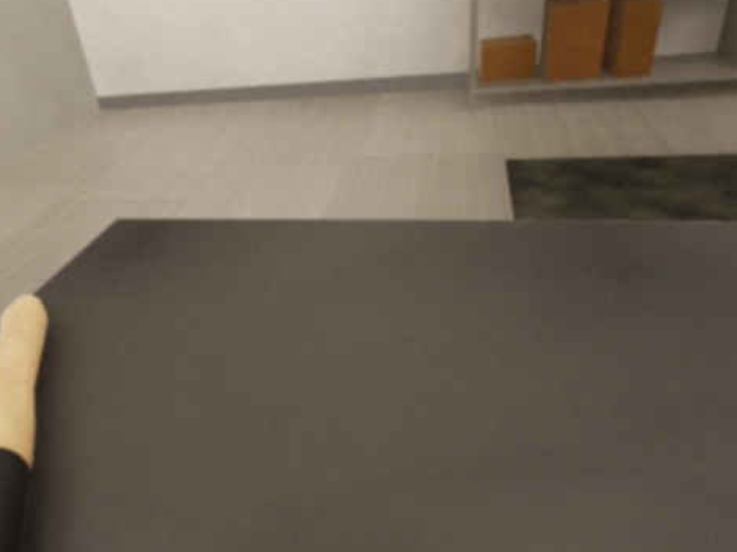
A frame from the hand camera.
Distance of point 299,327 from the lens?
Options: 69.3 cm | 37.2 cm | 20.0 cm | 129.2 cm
20.0 cm
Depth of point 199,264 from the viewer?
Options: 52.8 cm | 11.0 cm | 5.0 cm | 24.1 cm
24.1 cm
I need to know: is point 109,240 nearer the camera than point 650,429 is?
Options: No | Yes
No
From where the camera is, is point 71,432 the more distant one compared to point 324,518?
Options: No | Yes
Yes
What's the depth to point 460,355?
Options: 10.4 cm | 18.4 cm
18.4 cm
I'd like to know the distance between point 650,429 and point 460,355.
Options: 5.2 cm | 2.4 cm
5.2 cm
